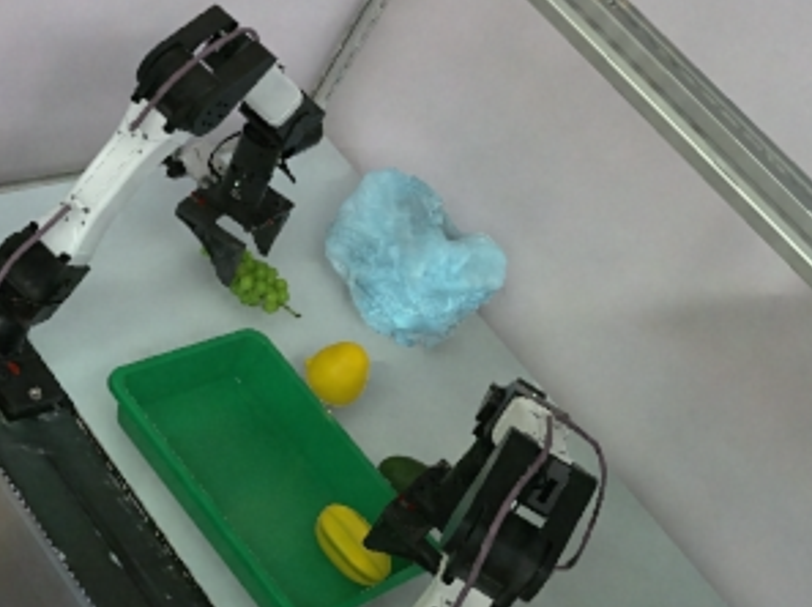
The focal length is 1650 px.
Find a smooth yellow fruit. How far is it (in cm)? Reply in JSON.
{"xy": [343, 359], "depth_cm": 207.0}
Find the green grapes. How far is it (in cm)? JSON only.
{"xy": [261, 285], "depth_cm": 212.0}
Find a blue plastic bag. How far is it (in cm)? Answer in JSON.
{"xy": [381, 236], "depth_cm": 230.6}
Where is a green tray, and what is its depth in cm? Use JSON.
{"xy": [277, 468], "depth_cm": 197.6}
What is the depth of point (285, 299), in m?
2.136
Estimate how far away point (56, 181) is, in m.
2.252
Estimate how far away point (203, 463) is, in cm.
192.3
